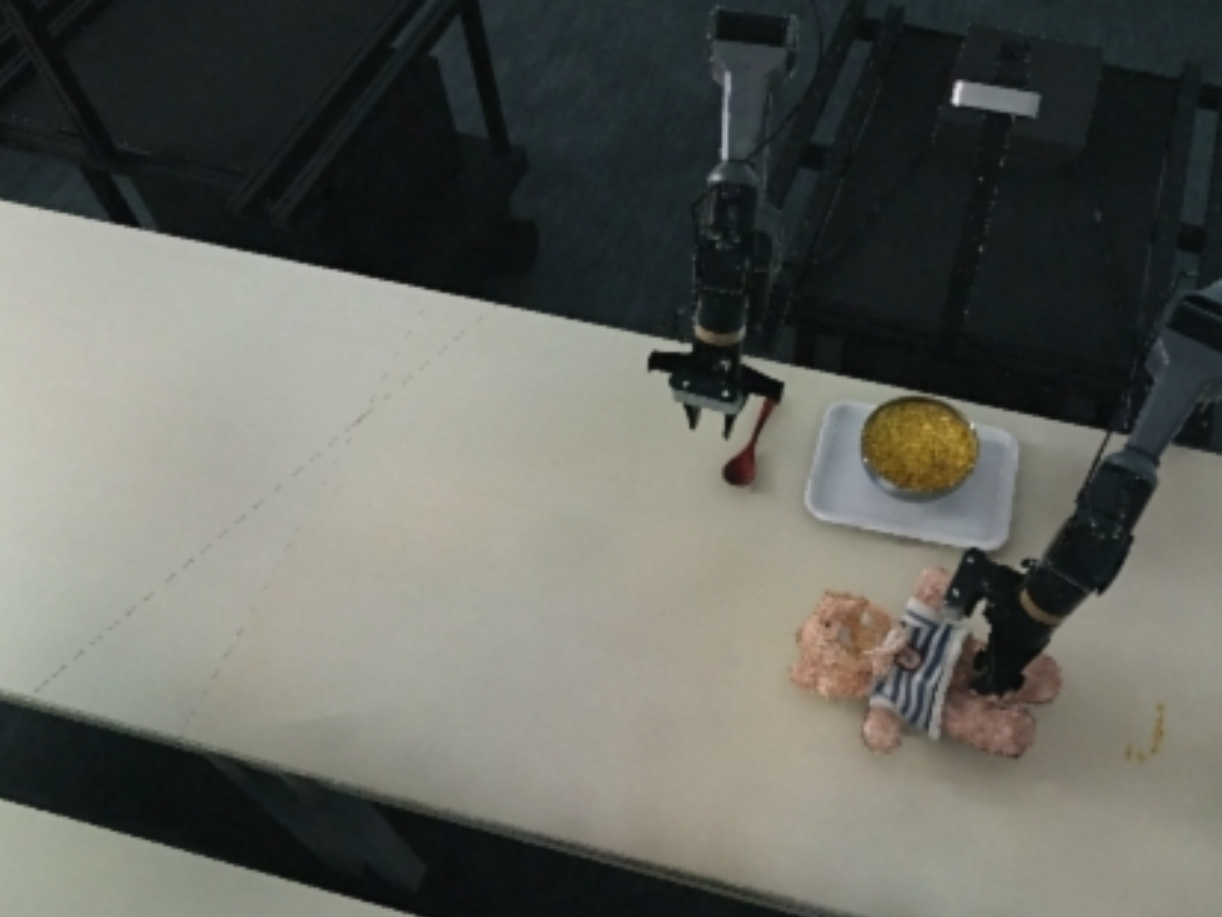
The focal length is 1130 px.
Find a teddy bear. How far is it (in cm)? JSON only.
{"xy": [906, 681], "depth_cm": 123.7}
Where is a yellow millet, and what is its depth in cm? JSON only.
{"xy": [921, 468], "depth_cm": 141.2}
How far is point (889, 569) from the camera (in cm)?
140.3
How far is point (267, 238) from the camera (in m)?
2.110
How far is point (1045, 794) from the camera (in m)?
1.250
